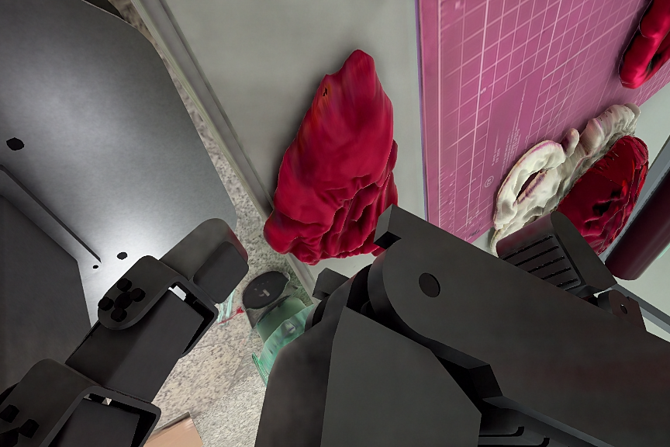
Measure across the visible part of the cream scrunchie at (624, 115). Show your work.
Physical size ≈ 3.2 cm
Opposite edges: (592, 118), (612, 146)
Apparent size = √((612 − 592)² + (146 − 118)²) = 34 px
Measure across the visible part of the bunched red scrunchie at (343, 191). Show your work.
Physical size ≈ 9.7 cm
Opposite edges: (315, 264), (375, 65)
Apparent size = √((375 − 315)² + (264 − 65)²) = 208 px
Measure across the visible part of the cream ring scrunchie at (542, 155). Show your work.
Physical size ≈ 9.7 cm
Opposite edges: (494, 212), (572, 128)
Apparent size = √((572 − 494)² + (212 − 128)²) = 115 px
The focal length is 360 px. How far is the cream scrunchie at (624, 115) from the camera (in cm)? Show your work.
Depth = focal length × physical size / apparent size = 360 × 3.2 / 34 = 33.9 cm
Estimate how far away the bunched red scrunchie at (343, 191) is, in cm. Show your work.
Depth = focal length × physical size / apparent size = 360 × 9.7 / 208 = 16.8 cm
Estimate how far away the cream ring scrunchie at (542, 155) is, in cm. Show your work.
Depth = focal length × physical size / apparent size = 360 × 9.7 / 115 = 30.4 cm
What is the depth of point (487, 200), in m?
0.30
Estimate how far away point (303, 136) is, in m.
0.15
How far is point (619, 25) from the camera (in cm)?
26.2
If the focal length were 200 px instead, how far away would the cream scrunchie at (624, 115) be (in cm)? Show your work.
Depth = focal length × physical size / apparent size = 200 × 3.2 / 34 = 18.8 cm
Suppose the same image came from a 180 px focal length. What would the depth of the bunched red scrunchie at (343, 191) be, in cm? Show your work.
Depth = focal length × physical size / apparent size = 180 × 9.7 / 208 = 8.4 cm
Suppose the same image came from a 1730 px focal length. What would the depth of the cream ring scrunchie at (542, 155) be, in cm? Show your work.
Depth = focal length × physical size / apparent size = 1730 × 9.7 / 115 = 145.9 cm
